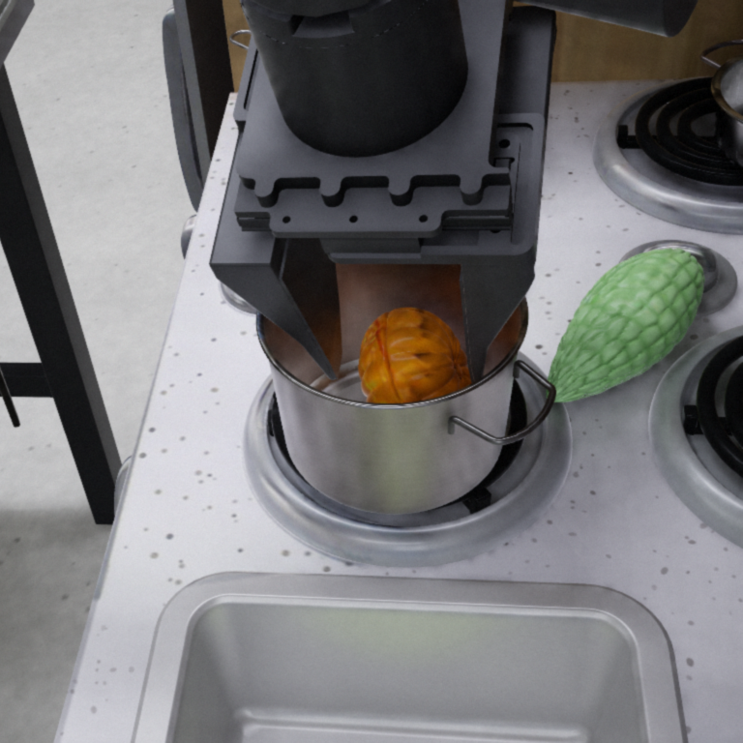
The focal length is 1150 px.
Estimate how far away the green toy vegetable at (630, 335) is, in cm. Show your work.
Physical size ≈ 3.9 cm
Edge pixels: (587, 292), (657, 362)
Size in pixels = √((657 - 587)² + (362 - 292)²) = 99 px
Depth = focal length × physical size / size in pixels = 1150 × 3.9 / 99 = 45.3 cm
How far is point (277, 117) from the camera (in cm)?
34.7
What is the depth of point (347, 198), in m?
0.332
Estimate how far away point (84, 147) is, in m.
1.784
